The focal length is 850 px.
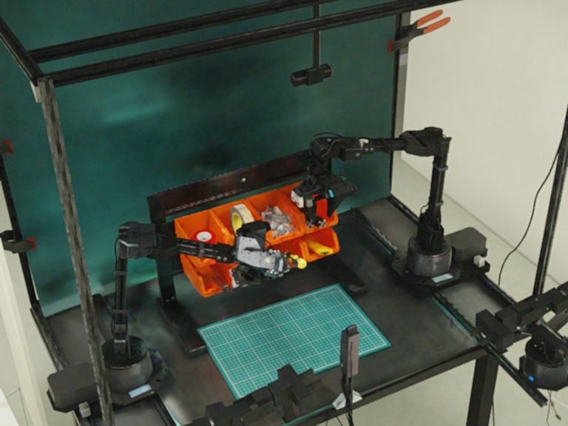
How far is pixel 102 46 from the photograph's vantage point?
1501 millimetres

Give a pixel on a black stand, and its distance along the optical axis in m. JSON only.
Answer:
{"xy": [283, 164], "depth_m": 2.377}

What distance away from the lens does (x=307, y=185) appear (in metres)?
2.22

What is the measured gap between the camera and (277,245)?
2472 mm

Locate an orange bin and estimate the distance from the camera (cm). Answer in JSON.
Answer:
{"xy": [271, 202], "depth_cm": 240.6}

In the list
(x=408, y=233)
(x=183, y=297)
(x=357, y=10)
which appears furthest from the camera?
(x=408, y=233)

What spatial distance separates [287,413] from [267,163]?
0.78 meters

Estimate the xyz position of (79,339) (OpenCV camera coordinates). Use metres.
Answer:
(-0.564, 0.350, 2.351)

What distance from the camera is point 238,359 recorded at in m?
2.27

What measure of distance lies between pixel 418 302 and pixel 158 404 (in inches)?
31.71

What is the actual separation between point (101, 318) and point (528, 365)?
3.794ft

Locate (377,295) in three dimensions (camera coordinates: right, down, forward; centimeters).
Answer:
(27.3, 24.0, 248.1)

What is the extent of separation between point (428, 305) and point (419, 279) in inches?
3.15

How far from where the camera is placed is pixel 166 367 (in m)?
2.19

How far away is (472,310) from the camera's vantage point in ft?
7.94

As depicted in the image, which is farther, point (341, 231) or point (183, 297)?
point (341, 231)

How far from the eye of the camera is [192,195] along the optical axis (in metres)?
2.28

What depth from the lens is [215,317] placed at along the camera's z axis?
2412 millimetres

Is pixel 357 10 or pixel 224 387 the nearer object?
pixel 357 10
